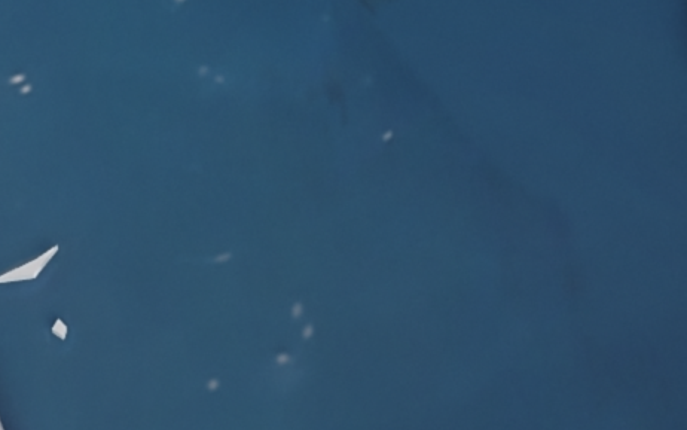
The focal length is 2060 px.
- what depth is point (604, 271) at
[centimetres]
- Around 40.1 cm.
- what depth is point (6, 162) at
[centimetres]
- Around 41.1 cm.
- what depth is point (498, 302) at
[centimetres]
- Around 39.7 cm.
- what depth is point (620, 30) at
[centimetres]
- Around 43.2 cm.
- what depth is point (33, 180) at
[centimetres]
- Around 40.9 cm.
- what depth is point (390, 79) at
[centimetres]
- Around 42.4 cm.
